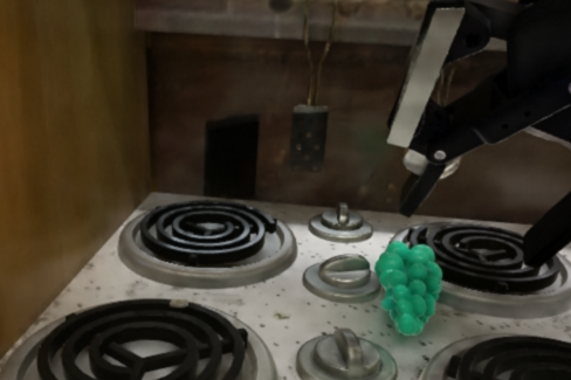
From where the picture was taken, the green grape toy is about 0.323m away.
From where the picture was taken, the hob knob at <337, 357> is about 0.285m away.
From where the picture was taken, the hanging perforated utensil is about 0.424m away.
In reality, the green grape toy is 0.036m wide.
